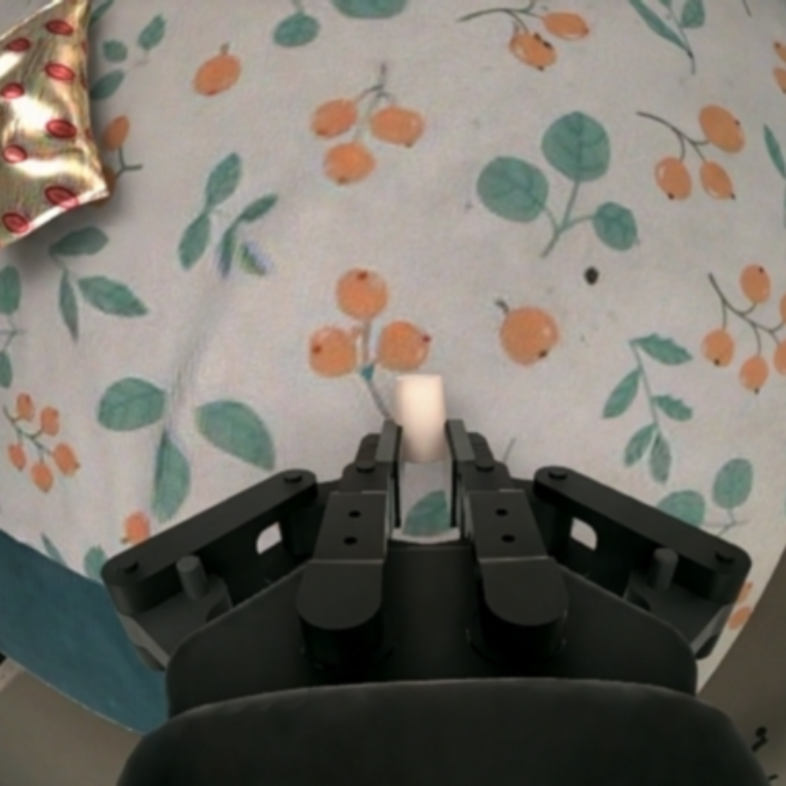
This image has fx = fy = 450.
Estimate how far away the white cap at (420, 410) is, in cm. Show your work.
True size ≈ 2.9 cm
Opposite edges: (420, 375), (420, 463)
Size in the image = 463 - 375 = 88 px
Depth = focal length · true size / size in the image = 450 · 2.9 / 88 = 14.8 cm
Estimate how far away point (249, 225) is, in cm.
17.7
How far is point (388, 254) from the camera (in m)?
0.18
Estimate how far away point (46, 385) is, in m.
0.19
